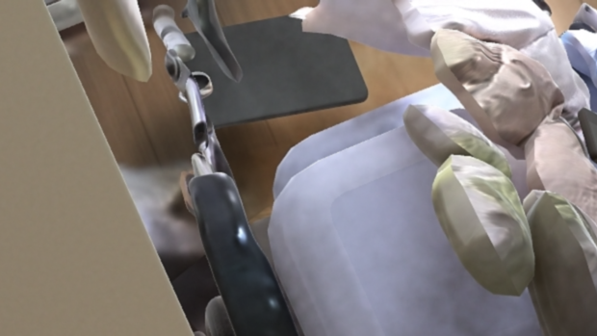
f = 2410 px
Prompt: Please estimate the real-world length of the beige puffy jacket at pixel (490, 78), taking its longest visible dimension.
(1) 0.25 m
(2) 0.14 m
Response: (2)

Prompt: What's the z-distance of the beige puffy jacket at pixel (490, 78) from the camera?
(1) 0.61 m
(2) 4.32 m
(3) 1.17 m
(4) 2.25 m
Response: (4)

